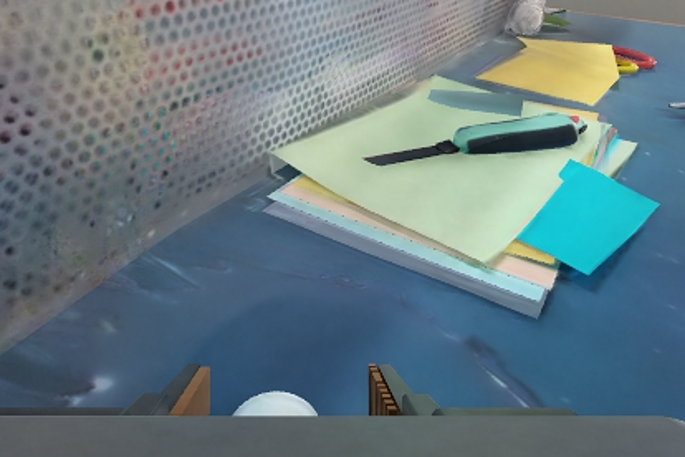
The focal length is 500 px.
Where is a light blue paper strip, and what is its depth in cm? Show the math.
Location: (495, 100)
Edge pixels: (430, 94), (522, 106)
Span in the image = √((522 − 430)² + (106 − 94)²) = 93 px
True span ≈ 10.2 cm
Distance = focal length × true span / span in the image = 500 × 10.2 / 93 = 54.8 cm
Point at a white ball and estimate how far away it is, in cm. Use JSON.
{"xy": [535, 19], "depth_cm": 85.7}
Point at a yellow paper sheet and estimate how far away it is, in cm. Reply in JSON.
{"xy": [593, 76], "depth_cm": 65.9}
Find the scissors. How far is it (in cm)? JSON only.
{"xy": [627, 65], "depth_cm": 70.8}
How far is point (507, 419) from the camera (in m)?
0.076
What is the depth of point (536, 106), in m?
0.571
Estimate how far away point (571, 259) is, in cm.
34.7
